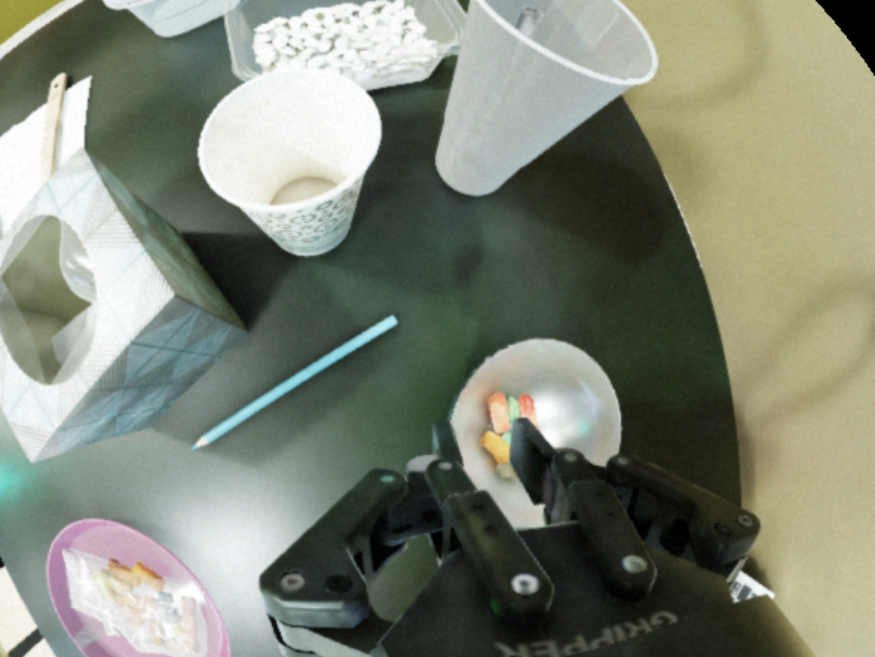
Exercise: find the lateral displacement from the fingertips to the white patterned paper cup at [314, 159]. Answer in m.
left: 0.09 meters
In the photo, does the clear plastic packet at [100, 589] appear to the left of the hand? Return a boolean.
true
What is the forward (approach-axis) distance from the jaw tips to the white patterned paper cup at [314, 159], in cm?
approximately 12 centimeters
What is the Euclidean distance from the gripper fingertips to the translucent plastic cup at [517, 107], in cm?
approximately 16 centimeters
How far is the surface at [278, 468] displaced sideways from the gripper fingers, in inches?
left: 5 inches
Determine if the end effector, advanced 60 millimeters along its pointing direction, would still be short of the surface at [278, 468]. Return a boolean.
true
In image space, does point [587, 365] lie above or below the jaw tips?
above
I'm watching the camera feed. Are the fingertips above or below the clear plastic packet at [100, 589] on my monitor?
above
